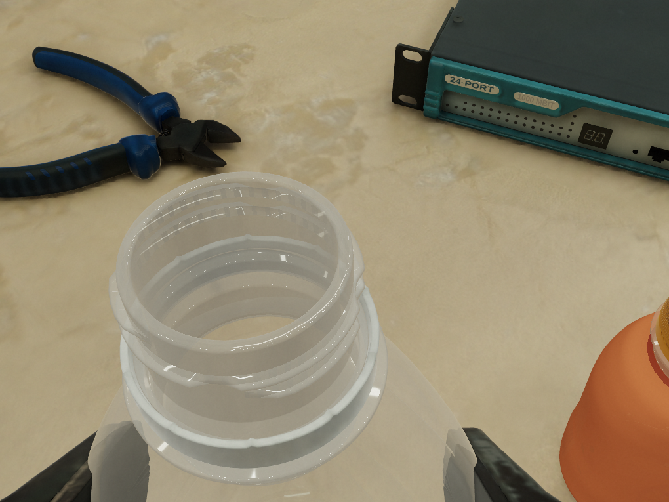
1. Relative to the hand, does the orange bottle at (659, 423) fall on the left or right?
right
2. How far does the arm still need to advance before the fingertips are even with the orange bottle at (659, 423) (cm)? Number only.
7.6
